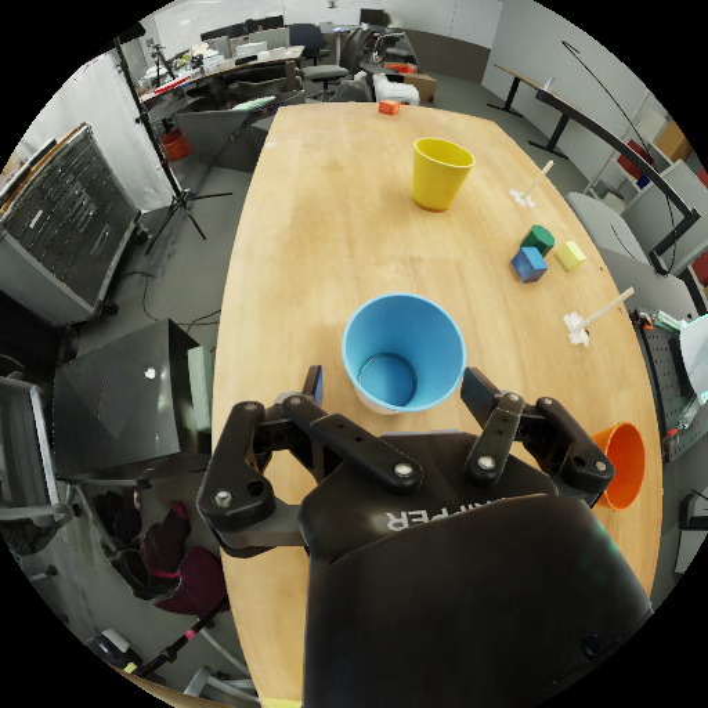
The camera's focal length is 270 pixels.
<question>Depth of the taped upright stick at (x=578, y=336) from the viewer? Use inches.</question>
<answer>I'd estimate 10.3 inches.</answer>
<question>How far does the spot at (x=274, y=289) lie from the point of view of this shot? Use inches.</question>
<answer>The spot at (x=274, y=289) sits about 10.7 inches away.</answer>
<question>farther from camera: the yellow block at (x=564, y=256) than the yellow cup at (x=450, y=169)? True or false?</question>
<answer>True.</answer>
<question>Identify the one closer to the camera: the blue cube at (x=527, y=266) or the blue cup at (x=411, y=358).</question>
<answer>It's the blue cup.</answer>
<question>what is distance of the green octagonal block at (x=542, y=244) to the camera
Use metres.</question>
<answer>Approximately 0.272 metres.</answer>
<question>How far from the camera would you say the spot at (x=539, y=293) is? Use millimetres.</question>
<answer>It's roughly 285 millimetres from the lens.</answer>
